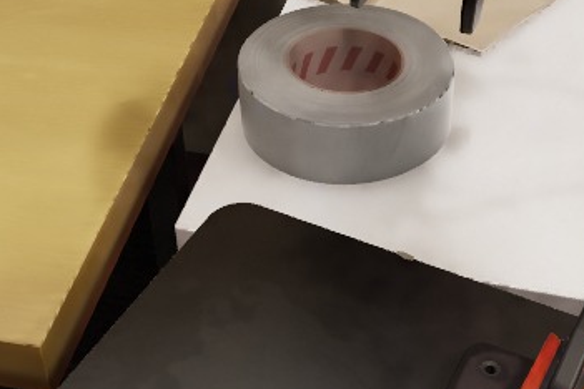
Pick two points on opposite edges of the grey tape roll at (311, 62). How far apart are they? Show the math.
Physical size ≈ 13.8 cm
Opposite edges: (239, 93), (452, 93)
Size in pixels = 452 − 239 = 213 px
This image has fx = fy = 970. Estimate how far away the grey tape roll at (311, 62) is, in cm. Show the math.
Distance = focal length × physical size / size in pixels = 970 × 13.8 / 213 = 62.8 cm
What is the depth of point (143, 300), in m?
0.464
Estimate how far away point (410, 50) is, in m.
0.661
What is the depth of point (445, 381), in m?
0.421
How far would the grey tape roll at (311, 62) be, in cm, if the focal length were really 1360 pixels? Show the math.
Distance = focal length × physical size / size in pixels = 1360 × 13.8 / 213 = 88.1 cm
